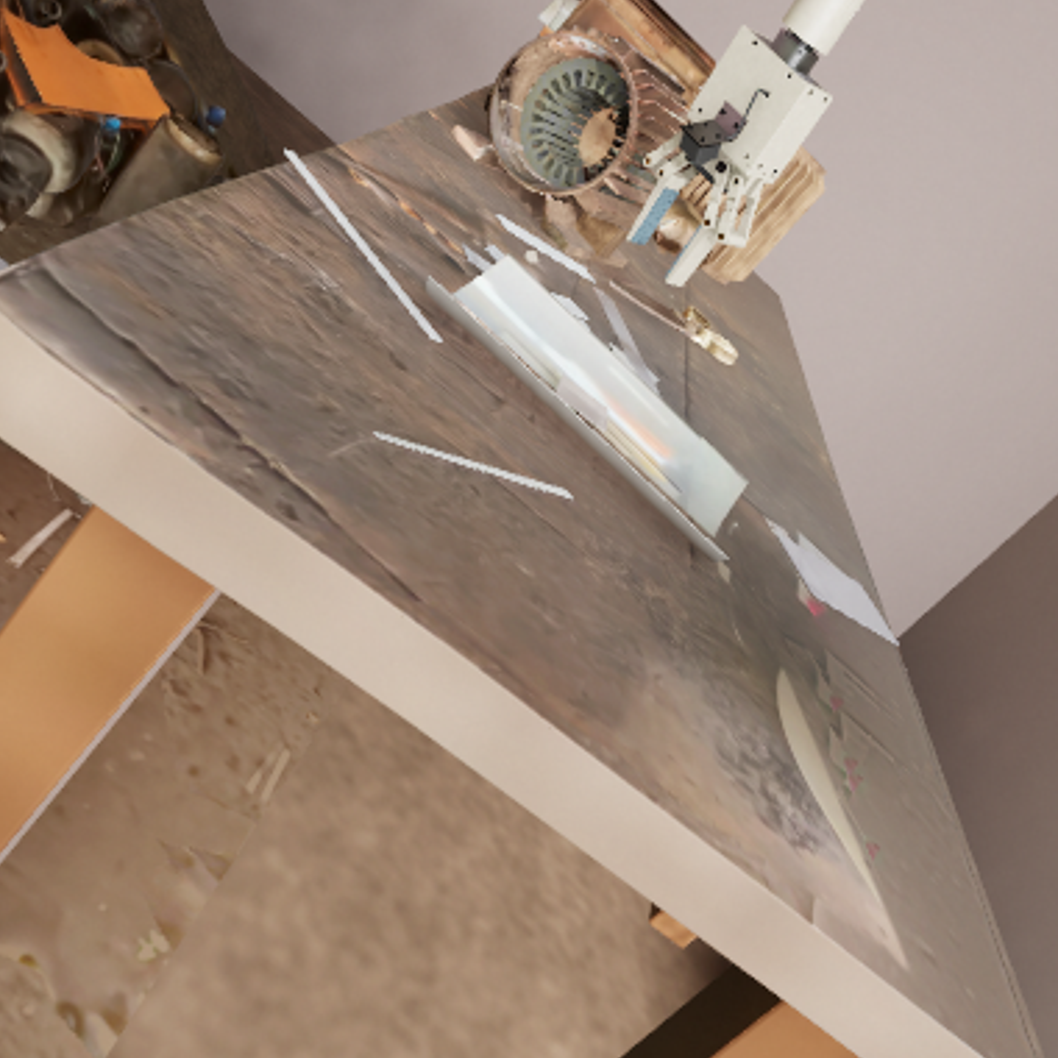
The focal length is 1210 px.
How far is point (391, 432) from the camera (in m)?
0.556
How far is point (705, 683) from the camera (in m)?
0.612
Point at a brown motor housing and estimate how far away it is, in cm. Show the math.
Pixel: (650, 104)
Endpoints: (540, 194), (651, 59)
Span in pixels = √((651 - 540)² + (194 - 59)²) = 175 px
Real span ≈ 15.8 cm
Distance from the camera = focal length × real span / span in pixels = 1210 × 15.8 / 175 = 109.2 cm
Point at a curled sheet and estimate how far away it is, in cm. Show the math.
Pixel: (574, 354)
Endpoints: (473, 279), (726, 517)
Span in pixels = √((726 - 473)² + (517 - 279)²) = 347 px
Real span ≈ 23.1 cm
Distance from the camera = focal length × real span / span in pixels = 1210 × 23.1 / 347 = 80.6 cm
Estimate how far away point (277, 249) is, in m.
0.614
